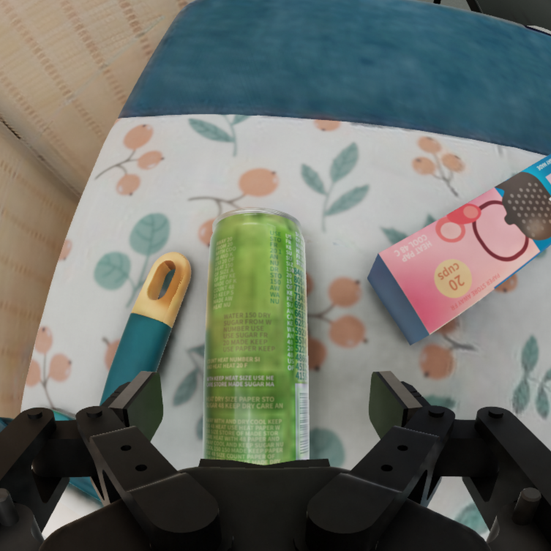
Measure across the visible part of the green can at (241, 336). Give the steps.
Physical span ≈ 5.4 cm
Edges: (204, 336), (308, 336)
Apparent span = 308 − 204 = 104 px
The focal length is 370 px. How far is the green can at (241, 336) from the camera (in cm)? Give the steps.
Depth = focal length × physical span / apparent span = 370 × 5.4 / 104 = 19.2 cm
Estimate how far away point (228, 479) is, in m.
0.07
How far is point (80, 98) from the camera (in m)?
0.45
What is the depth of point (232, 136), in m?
0.28
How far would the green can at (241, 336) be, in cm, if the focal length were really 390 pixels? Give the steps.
Depth = focal length × physical span / apparent span = 390 × 5.4 / 104 = 20.2 cm
